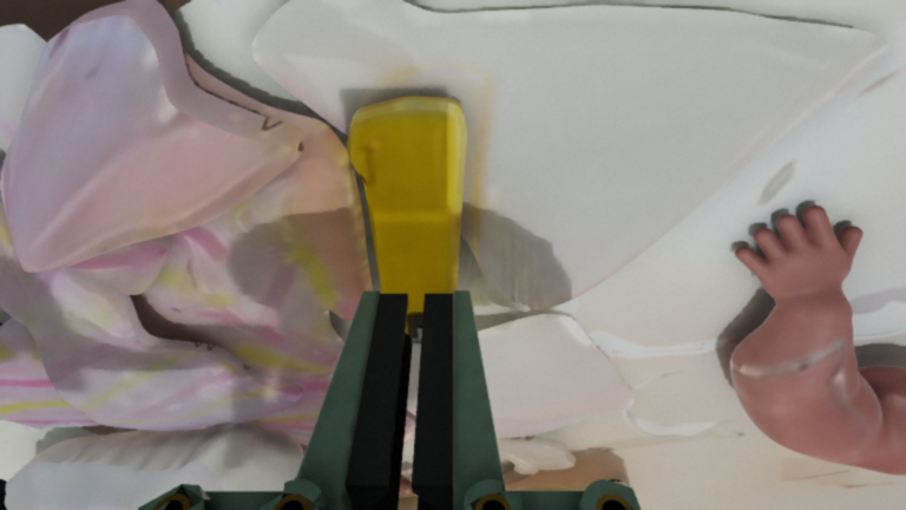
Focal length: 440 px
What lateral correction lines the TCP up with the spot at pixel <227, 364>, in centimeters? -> 8.5 cm left
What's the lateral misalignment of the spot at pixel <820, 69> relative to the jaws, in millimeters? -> 102 mm right
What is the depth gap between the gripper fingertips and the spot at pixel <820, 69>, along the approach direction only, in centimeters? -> ~3.3 cm
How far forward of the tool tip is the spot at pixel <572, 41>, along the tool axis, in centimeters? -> ~3.9 cm
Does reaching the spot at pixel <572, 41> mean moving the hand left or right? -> right
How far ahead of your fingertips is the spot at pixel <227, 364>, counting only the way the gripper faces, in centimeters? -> ~3.2 cm
